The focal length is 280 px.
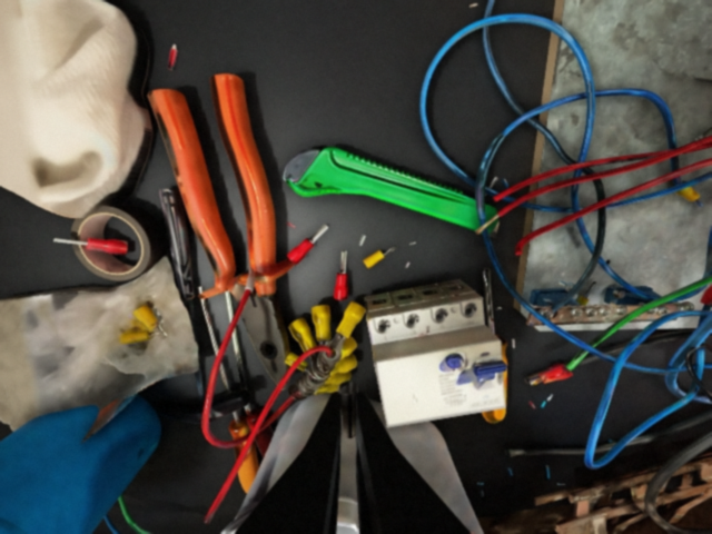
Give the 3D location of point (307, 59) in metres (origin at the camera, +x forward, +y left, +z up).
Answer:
(0.183, 0.032, 0.136)

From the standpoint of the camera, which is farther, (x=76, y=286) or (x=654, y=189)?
(x=76, y=286)

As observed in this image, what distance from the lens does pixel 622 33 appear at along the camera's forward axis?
17.4 centimetres

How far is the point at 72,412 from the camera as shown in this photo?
20.9 centimetres

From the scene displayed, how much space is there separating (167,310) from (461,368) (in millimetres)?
211

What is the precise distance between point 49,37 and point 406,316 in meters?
0.257

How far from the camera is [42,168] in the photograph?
0.574ft

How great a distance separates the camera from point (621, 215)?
0.667 ft

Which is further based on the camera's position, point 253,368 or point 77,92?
point 253,368

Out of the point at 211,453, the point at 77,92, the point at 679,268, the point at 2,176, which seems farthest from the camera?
the point at 211,453

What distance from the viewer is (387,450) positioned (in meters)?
0.066

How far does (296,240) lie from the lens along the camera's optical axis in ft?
0.702

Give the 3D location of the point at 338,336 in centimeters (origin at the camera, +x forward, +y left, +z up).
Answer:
(20.7, 1.3, -5.1)

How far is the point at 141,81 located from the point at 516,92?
247 mm

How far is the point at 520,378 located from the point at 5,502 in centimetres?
35.5

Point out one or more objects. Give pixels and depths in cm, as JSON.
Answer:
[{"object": "blue wire", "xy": [518, 18], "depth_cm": 15.7}, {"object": "orange pliers", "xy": [260, 237], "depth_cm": 19.1}, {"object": "plastic bag", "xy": [155, 335], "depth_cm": 21.0}, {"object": "green utility knife", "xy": [432, 199], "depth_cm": 19.4}, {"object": "white circuit breaker", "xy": [458, 362], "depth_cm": 16.0}]

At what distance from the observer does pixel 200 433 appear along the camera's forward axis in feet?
0.852

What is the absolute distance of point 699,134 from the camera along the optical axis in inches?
7.47
